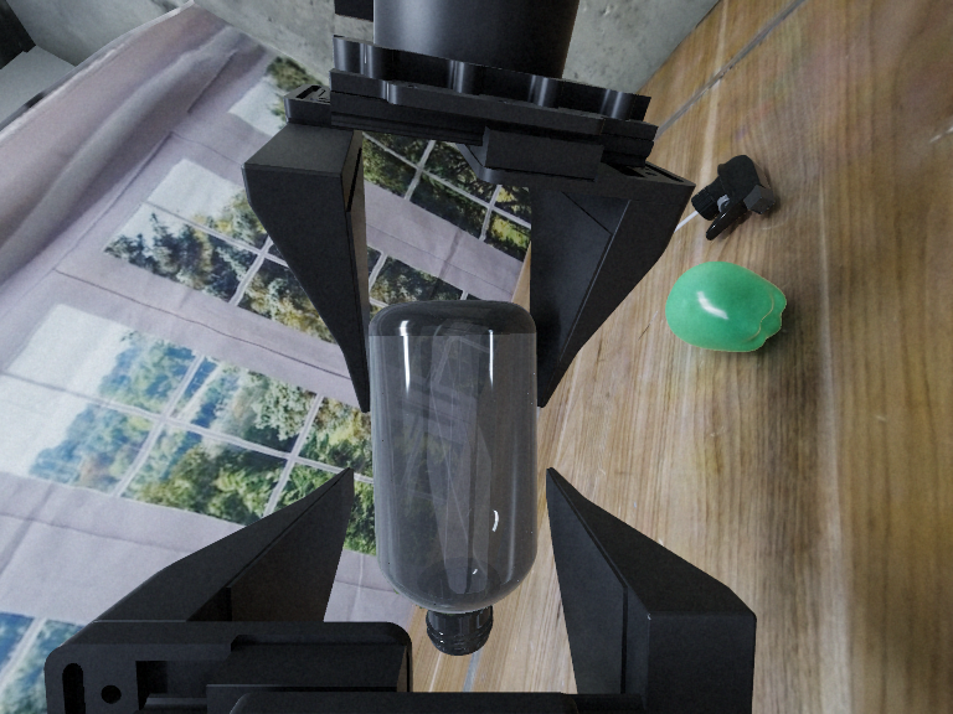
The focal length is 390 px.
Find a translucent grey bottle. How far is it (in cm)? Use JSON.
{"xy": [456, 557], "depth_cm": 12.2}
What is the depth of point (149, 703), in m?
0.062
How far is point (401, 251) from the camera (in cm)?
86.6
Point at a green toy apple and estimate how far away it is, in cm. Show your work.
Location: (709, 303)
Edges: (715, 350), (735, 264)
Size in pixels = sqrt((735 - 715)^2 + (350 - 264)^2) = 88 px
Physical size ≈ 6.5 cm
Distance from the camera = focal length * physical size / size in pixels = 390 * 6.5 / 88 = 28.8 cm
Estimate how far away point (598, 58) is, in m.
0.746
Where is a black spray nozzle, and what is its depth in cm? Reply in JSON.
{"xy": [716, 200], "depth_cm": 38.0}
